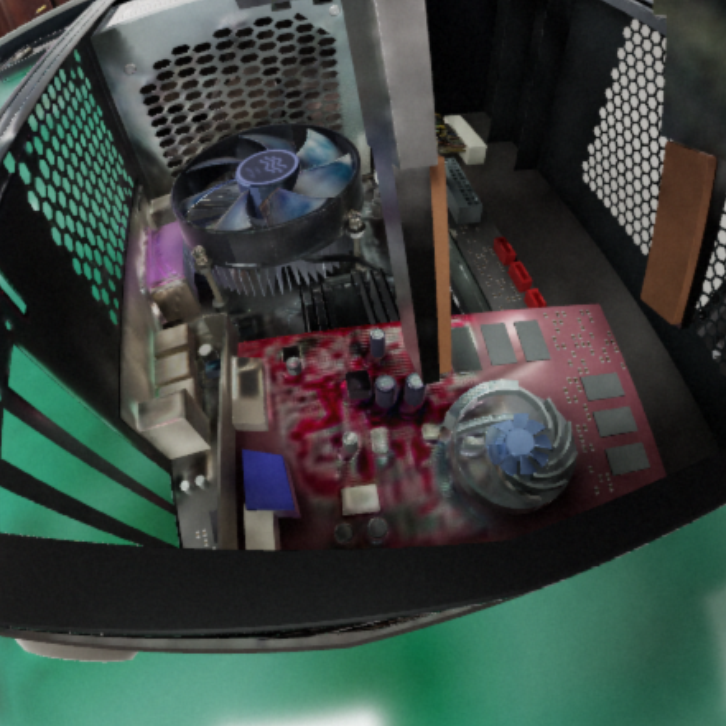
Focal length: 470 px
(1) In this image, which is closer: the blue cpu cooler fan at 285,178 or the point at 562,621?
Solution: The point at 562,621 is in front.
(2) For this image, determine the depth of the point at 371,231. [inches]
Solution: The camera is 10.5 inches from the point at 371,231.
(3) Which one's further back, the point at 660,260 or the point at 537,160?
Solution: The point at 537,160, it's more distant.
(4) Distance from camera to the point at 25,585: does it exceed 0.6 inches? Write 1 for yes and 0 for no.
Solution: 1
(5) Guess how far the point at 66,685 is from the lens. [inches]
Solution: 6.3 inches or so.
(6) Need depth of the point at 348,68 from the camera. [inches]
Solution: Depth: 9.3 inches.
